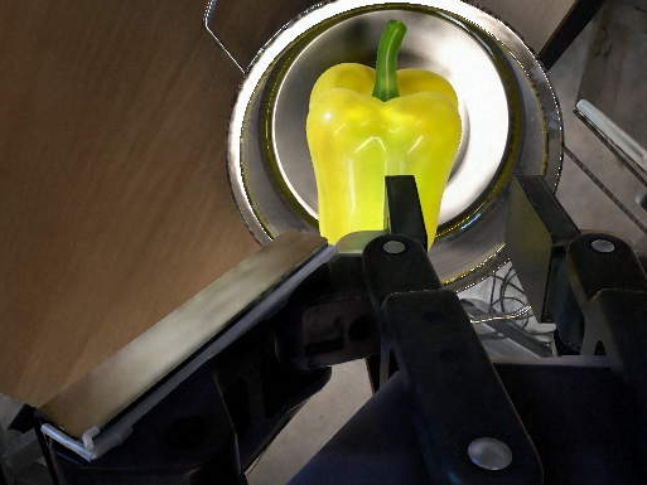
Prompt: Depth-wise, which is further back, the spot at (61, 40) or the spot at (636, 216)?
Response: The spot at (636, 216).

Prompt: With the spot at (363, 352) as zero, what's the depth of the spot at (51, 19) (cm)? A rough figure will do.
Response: 8 cm.

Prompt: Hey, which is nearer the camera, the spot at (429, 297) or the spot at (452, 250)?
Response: The spot at (429, 297).

